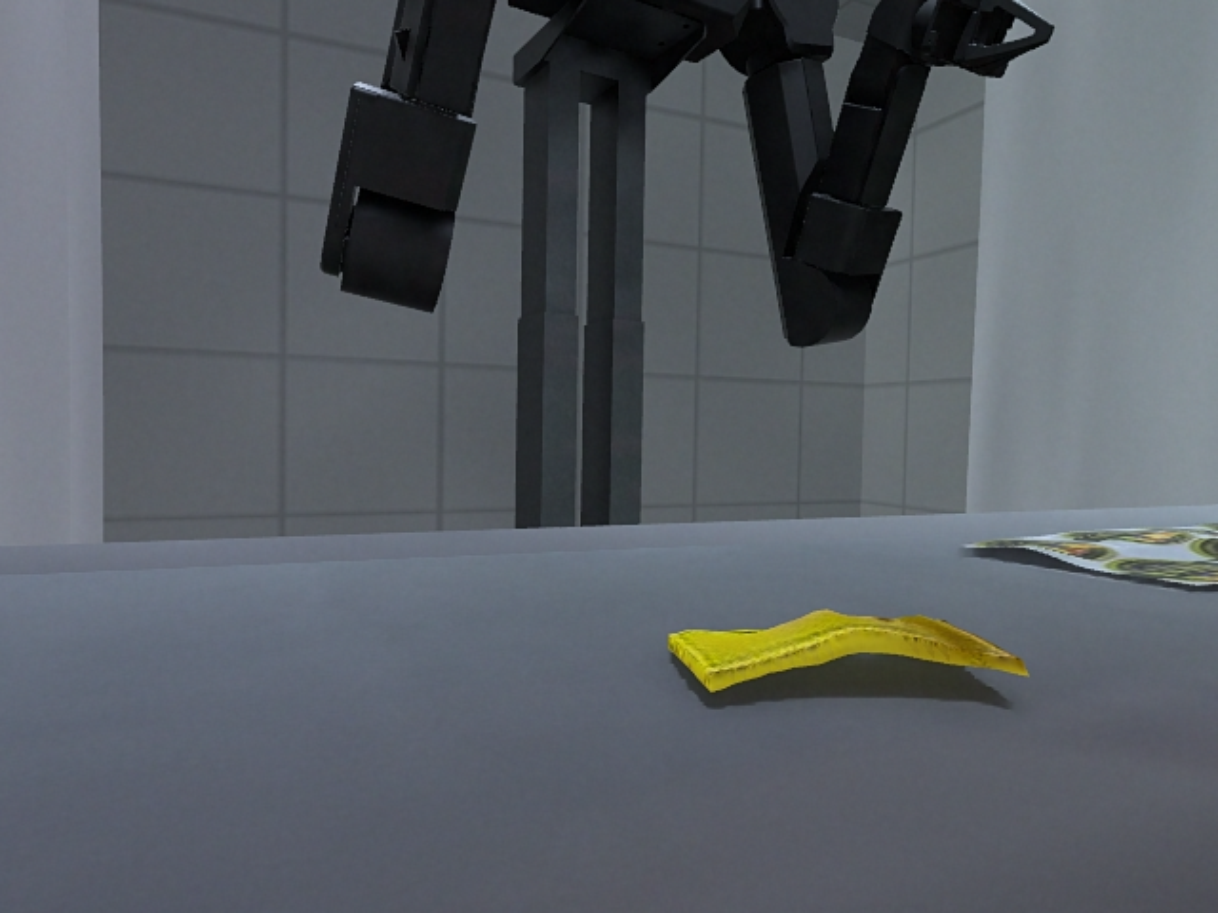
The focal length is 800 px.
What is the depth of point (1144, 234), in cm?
85.6
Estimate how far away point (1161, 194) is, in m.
0.844
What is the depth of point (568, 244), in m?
0.952
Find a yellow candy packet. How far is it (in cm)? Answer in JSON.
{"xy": [739, 649], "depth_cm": 14.2}
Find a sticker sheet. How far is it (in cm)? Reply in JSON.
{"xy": [1119, 552], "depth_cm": 30.1}
